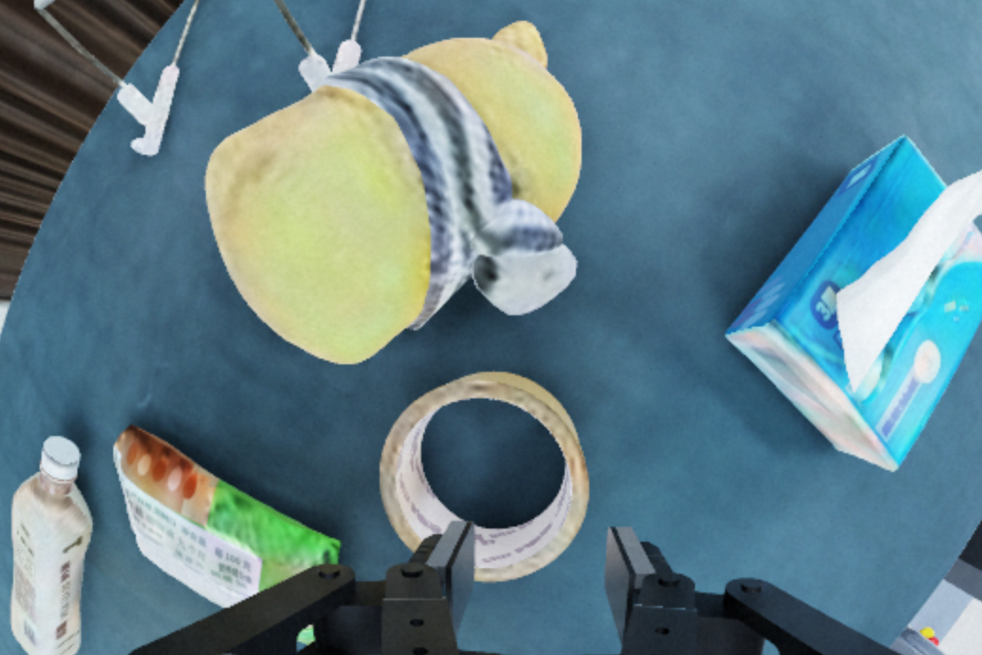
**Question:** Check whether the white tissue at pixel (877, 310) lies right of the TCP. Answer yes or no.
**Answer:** yes

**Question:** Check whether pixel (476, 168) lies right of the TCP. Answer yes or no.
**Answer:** no

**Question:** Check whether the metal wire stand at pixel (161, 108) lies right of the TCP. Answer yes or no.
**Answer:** no

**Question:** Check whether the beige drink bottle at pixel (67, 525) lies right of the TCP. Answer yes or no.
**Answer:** no

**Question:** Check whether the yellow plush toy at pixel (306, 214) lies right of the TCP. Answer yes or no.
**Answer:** no

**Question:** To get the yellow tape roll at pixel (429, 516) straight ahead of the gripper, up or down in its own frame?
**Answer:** down

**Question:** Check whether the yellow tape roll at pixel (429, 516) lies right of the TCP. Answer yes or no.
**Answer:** no

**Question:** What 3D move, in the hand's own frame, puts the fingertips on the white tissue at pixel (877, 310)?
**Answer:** right 12.3 centimetres / up 7.8 centimetres / forward 1.3 centimetres

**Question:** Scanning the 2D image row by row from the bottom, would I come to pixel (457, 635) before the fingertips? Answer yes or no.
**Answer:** yes

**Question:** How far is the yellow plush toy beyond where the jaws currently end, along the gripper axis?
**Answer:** 0.8 centimetres

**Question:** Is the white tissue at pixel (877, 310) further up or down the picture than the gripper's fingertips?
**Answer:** up

